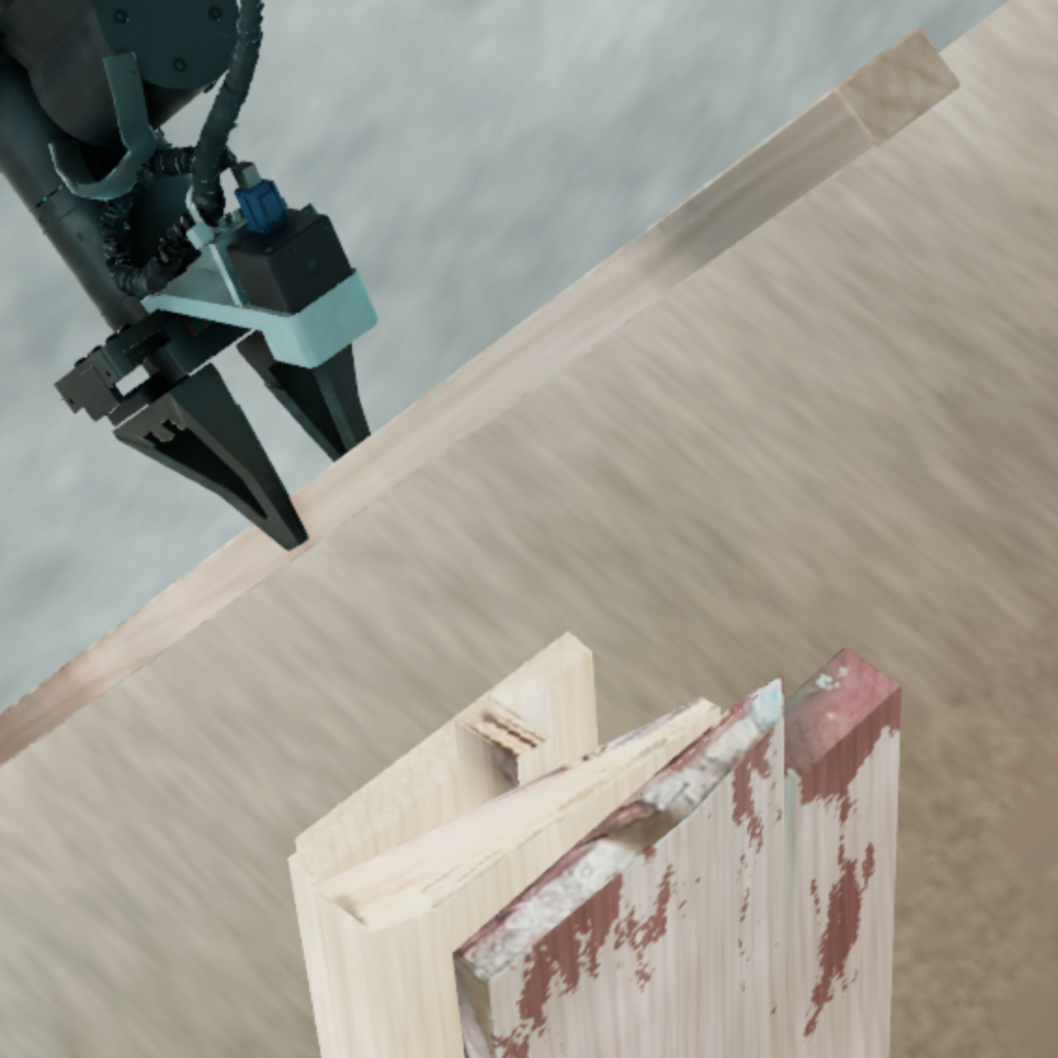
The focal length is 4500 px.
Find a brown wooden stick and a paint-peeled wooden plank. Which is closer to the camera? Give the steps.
Brown wooden stick: pixel (449, 408), depth ≈ 149.3 cm
Paint-peeled wooden plank: pixel (684, 898), depth ≈ 230.8 cm
Depths: 149.3 < 230.8
Closer to the camera: brown wooden stick
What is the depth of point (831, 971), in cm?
253.1
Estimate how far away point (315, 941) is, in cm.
233.6
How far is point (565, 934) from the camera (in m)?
2.23
